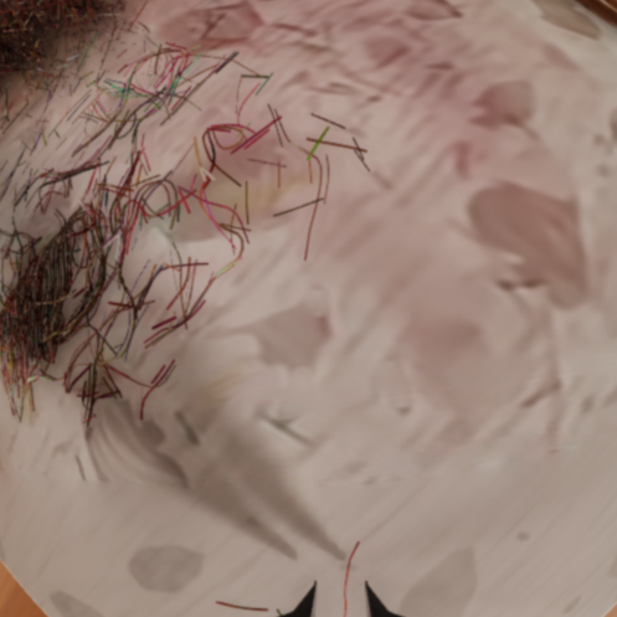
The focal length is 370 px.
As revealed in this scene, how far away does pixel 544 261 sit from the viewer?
0.446 feet

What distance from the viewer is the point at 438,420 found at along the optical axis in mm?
134

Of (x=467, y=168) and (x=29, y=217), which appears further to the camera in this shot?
(x=29, y=217)

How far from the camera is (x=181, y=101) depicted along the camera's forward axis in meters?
0.161

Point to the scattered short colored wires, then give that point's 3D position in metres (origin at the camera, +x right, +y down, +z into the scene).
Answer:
(122, 235), at (-0.087, -0.035, 0.154)

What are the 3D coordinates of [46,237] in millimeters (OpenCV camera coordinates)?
(-139, -39, 158)

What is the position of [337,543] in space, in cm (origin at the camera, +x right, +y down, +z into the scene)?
(1.0, 9.9, 13.2)

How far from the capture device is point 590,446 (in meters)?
0.124

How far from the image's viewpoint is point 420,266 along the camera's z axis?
0.141 metres

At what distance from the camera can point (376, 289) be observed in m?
0.142

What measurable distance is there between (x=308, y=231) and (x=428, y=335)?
0.064 metres

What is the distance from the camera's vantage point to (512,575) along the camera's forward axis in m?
0.121

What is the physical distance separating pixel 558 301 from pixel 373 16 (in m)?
0.180

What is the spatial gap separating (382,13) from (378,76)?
55 millimetres

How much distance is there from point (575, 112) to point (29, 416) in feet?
1.111

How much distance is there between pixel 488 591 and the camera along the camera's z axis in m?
0.121

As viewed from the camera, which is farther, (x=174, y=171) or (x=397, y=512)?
(x=174, y=171)
